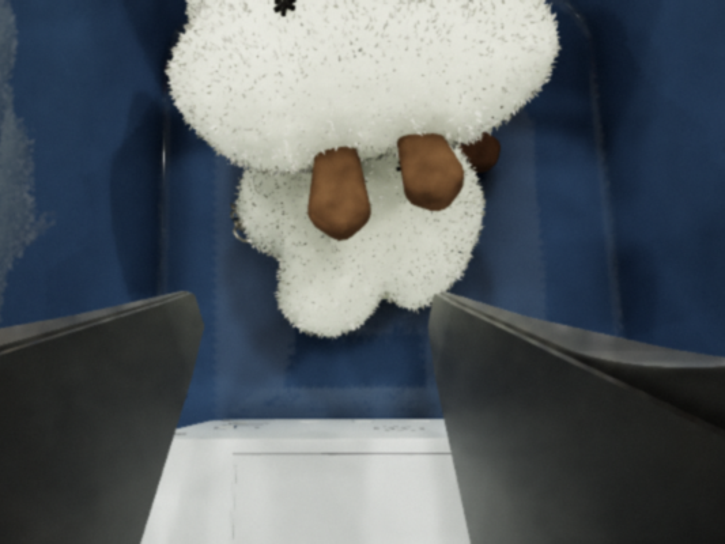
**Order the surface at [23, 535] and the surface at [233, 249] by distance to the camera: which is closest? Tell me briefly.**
The surface at [23, 535] is closest.

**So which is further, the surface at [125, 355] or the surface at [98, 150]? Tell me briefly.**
The surface at [98, 150].

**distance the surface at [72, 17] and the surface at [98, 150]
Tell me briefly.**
About 4 centimeters.

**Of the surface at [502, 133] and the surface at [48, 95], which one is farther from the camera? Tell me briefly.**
The surface at [502, 133] lies farther out.

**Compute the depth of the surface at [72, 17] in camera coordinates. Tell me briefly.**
Depth: 15 centimeters.

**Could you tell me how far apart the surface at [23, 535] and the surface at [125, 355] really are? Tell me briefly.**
I get 3 centimeters.

